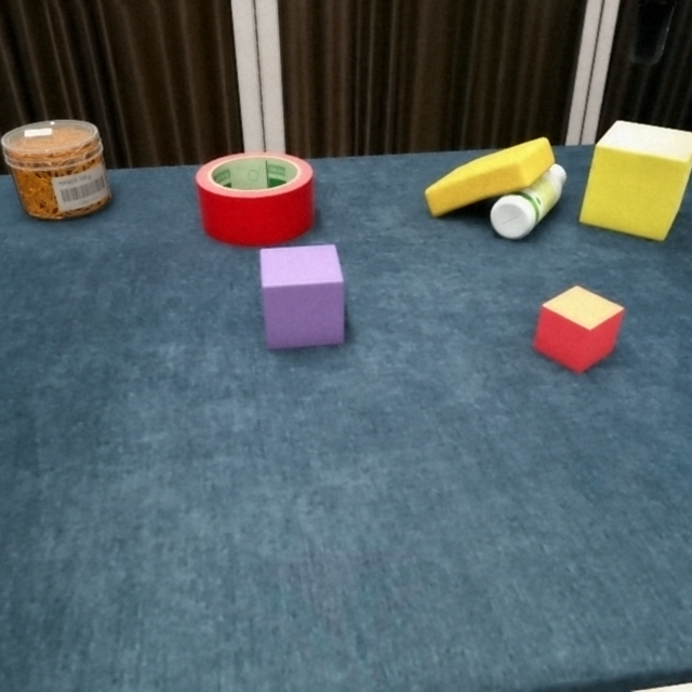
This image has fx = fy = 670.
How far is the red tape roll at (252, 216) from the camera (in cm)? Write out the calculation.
Real span ≈ 9.7 cm
Edge pixels: (199, 201), (313, 197)
Span in pixels = √((313 − 199)² + (201 − 197)²) = 114 px
Distance = focal length × real span / span in pixels = 670 × 9.7 / 114 = 57.0 cm
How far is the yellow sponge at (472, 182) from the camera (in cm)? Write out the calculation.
Real span ≈ 11.5 cm
Edge pixels: (426, 198), (553, 156)
Span in pixels = √((553 − 426)² + (198 − 156)²) = 134 px
Distance = focal length × real span / span in pixels = 670 × 11.5 / 134 = 57.5 cm
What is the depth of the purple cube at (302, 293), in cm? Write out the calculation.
Real span ≈ 6.9 cm
Edge pixels: (299, 246), (307, 346)
Span in pixels = √((307 − 299)² + (346 − 246)²) = 100 px
Distance = focal length × real span / span in pixels = 670 × 6.9 / 100 = 46.2 cm
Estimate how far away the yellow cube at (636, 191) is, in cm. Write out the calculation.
Real span ≈ 9.7 cm
Edge pixels: (627, 233), (651, 126)
Span in pixels = √((651 − 627)² + (233 − 126)²) = 110 px
Distance = focal length × real span / span in pixels = 670 × 9.7 / 110 = 59.1 cm
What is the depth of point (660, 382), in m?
0.424
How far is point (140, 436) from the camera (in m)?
0.386
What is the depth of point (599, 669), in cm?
27.5
